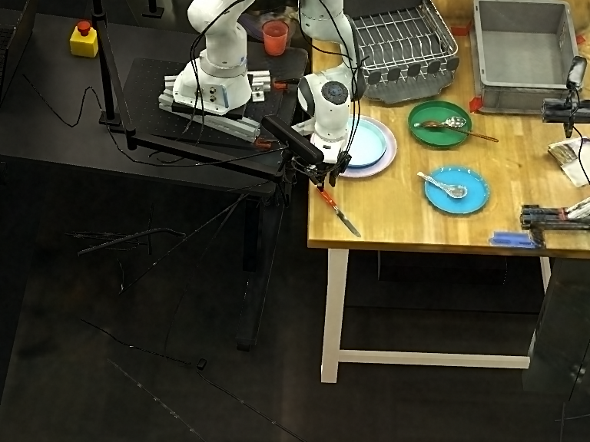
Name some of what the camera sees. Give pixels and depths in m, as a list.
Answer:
- silver spoon (452,192): 3.401 m
- knife (345,221): 3.330 m
- red plastic cup (273,47): 3.668 m

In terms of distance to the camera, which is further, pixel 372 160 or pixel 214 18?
pixel 372 160

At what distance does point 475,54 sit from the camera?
378.0 cm

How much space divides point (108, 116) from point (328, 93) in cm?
69.5

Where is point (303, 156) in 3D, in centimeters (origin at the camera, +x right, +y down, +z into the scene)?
(2.0, -14.2, 273.7)

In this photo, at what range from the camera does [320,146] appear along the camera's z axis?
3160 mm

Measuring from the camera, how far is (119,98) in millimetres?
2977

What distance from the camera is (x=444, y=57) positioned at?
142.08 inches

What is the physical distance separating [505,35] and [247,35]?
2.856 feet

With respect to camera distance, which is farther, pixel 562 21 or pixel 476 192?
pixel 562 21

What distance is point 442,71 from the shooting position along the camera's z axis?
3.71 meters

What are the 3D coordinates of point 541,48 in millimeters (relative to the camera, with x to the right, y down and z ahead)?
(764, -534, 3824)

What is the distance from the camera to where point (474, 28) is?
386.1 cm

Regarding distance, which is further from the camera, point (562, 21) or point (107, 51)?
point (562, 21)

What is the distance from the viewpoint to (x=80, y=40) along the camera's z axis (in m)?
3.63

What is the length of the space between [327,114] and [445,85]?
68.6 cm

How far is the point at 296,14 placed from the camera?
4173 mm

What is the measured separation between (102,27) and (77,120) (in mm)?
329
